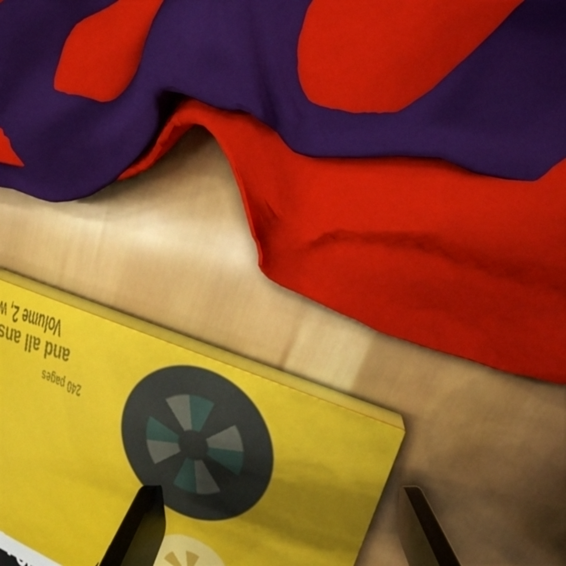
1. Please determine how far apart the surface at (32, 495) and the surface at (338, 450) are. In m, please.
0.150
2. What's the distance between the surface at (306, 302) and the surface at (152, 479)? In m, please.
0.100
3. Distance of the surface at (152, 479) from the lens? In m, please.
0.134
